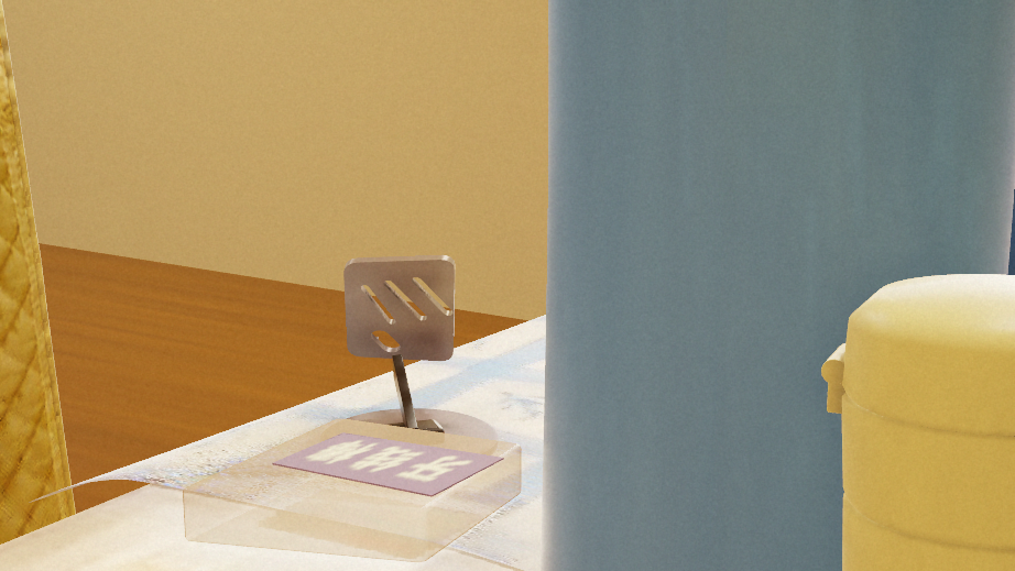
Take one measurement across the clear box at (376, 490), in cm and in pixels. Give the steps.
Physical size ~ 12.9 cm
Edges: (213, 475), (507, 502)
Size in the image = sqrt((507 - 213)**2 + (502 - 475)**2) = 295 px
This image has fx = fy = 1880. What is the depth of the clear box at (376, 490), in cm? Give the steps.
Distance from the camera = focal length * physical size / size in the image = 1880 * 12.9 / 295 = 82.2 cm
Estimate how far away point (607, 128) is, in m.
0.489
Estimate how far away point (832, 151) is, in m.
0.470
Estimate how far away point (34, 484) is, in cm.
133.2
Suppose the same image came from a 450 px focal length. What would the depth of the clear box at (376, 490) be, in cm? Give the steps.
Distance from the camera = focal length * physical size / size in the image = 450 * 12.9 / 295 = 19.7 cm
